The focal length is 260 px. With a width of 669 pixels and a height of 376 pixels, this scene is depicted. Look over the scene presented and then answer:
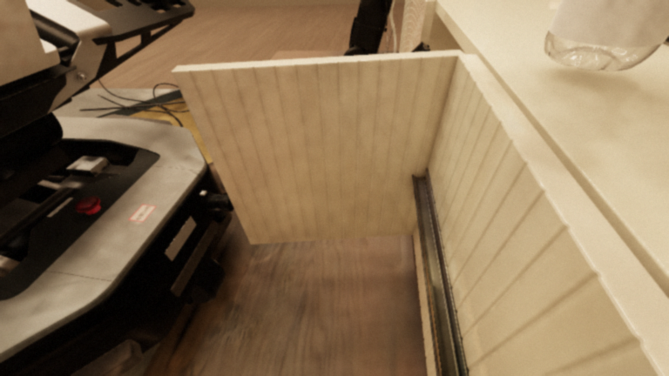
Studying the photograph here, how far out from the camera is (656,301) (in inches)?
3.33

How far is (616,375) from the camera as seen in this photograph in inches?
3.28

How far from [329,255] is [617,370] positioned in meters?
0.532

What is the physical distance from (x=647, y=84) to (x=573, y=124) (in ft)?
0.330

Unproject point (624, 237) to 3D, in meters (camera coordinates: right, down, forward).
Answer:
(0.119, 0.020, 0.107)

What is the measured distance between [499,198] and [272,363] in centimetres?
46.2

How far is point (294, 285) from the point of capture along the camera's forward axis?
0.548 m

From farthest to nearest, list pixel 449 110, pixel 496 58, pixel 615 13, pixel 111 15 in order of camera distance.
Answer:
pixel 111 15
pixel 449 110
pixel 496 58
pixel 615 13

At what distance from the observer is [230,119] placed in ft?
0.976

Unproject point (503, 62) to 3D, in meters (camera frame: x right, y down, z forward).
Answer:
(0.155, -0.115, 0.240)

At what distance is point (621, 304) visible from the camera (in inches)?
3.33

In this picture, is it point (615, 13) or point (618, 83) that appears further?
point (618, 83)

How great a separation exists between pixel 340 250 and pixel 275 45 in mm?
1695

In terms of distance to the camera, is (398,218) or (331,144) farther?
(398,218)

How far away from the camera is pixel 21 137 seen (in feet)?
1.062

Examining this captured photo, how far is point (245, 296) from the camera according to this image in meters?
0.536

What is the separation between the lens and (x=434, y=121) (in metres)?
0.311
